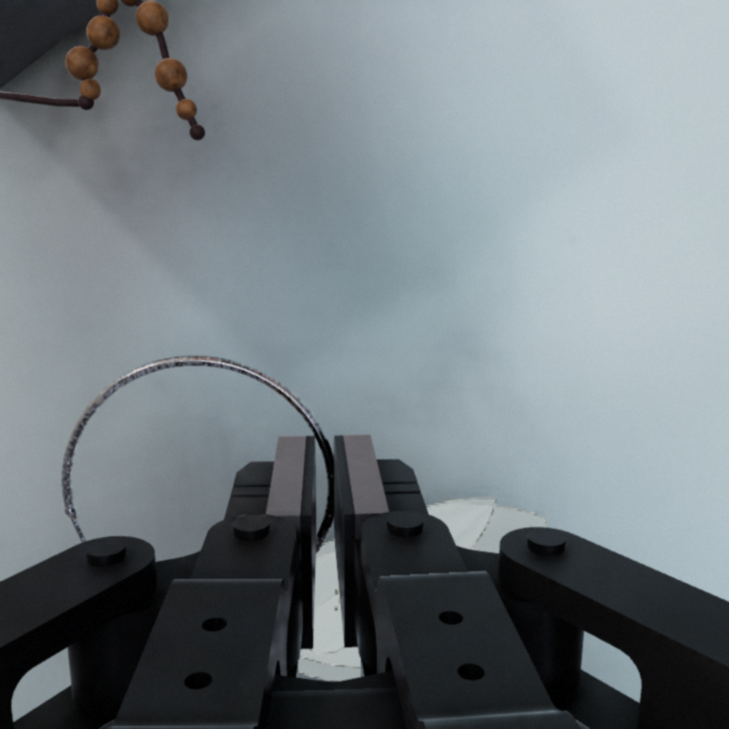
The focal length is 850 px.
Q: depth from camera for the surface at [636, 273]
In centimetres, please. Format: JSON
A: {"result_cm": 24.3}
Q: Of the two, the thin hoop bangle at pixel [311, 420] and the surface at [241, 317], which is closest to the camera? Format: JSON
A: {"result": "thin hoop bangle at pixel [311, 420]"}
Q: depth from camera for the brown bead bracelet at pixel [105, 27]
In centimetres, please. Format: JSON
A: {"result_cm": 15.9}
Q: Need depth of the surface at [3, 209] from the camera. In centimetres, please. Format: JSON
A: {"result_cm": 22.9}
Q: Which one is farther, camera-wise: the surface at [18, 723] or the surface at [420, 453]? Format: JSON
A: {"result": "surface at [420, 453]"}
